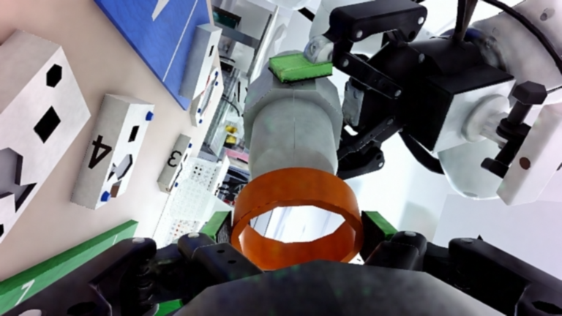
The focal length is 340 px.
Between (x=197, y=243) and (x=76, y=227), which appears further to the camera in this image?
(x=76, y=227)

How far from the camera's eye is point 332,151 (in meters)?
0.19

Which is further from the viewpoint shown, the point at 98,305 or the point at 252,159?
the point at 252,159

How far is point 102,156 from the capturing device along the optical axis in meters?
0.29

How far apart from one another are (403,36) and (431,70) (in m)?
0.05

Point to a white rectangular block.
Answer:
(106, 182)

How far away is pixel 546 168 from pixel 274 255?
0.569 ft

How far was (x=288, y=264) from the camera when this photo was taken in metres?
0.19

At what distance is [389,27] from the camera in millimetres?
213

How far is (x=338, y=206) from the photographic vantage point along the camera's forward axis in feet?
0.48

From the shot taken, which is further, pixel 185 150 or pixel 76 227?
pixel 185 150

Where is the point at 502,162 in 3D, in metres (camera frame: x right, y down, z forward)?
(0.153, 0.003, 0.232)

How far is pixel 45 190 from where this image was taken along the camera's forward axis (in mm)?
250

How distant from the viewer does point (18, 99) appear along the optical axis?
156 mm

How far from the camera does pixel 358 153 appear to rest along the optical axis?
11.97 inches

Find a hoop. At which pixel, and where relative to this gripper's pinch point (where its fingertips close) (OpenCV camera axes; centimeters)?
(245,239), offset (-2.6, 0.6, -0.1)

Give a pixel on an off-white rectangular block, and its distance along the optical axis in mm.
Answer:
[202, 50], 457 mm

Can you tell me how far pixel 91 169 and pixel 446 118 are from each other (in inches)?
11.28

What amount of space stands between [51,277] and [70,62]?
186 mm

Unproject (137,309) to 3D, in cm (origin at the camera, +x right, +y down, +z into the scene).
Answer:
(-5.0, 5.3, 11.7)
